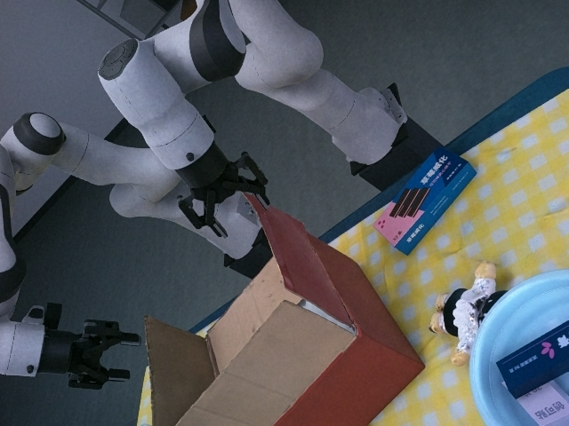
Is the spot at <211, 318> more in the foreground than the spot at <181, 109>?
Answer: Nope
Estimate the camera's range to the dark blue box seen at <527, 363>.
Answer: 83.6 centimetres
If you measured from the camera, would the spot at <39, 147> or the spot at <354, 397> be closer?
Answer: The spot at <354, 397>
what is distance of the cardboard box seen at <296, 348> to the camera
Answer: 93.3 centimetres
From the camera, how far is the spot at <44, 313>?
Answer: 108.6 centimetres
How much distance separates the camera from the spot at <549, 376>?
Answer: 82.7 centimetres
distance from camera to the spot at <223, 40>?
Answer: 83.1 centimetres
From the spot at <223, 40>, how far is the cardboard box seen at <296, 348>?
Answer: 47.4 centimetres
